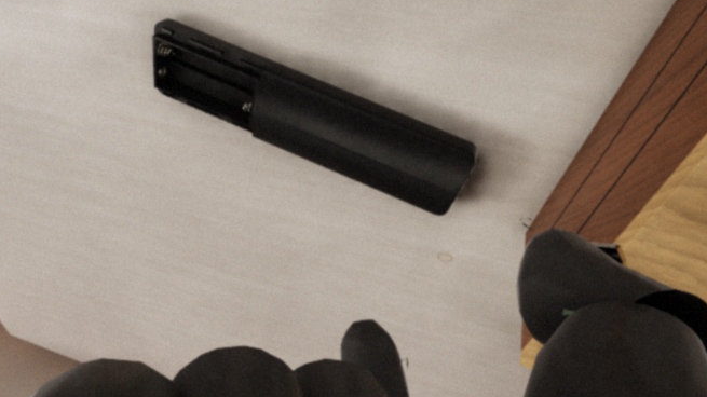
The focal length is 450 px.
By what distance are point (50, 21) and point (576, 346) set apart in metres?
0.266

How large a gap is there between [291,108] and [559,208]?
0.113 metres

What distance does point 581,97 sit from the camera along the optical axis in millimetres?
171

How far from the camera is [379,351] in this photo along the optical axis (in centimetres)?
12.9

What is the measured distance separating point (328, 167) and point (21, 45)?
0.603 feet

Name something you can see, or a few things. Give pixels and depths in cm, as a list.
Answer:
- black remote control (275, 108): 19.2 cm

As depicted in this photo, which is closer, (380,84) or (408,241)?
(380,84)

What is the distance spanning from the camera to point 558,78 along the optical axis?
169 millimetres

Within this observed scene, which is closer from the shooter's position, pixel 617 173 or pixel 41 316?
pixel 617 173

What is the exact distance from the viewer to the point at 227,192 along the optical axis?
25.5 centimetres

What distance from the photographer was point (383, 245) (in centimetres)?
24.2

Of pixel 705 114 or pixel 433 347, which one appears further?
pixel 433 347

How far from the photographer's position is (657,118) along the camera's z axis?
12.8 centimetres

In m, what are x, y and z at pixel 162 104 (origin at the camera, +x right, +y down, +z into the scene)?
(-0.100, -0.049, 0.231)

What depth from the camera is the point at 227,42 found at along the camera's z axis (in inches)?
7.70

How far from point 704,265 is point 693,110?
0.038 metres

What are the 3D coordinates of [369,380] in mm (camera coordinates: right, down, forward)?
(2, 30, 73)

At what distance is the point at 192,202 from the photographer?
269 mm
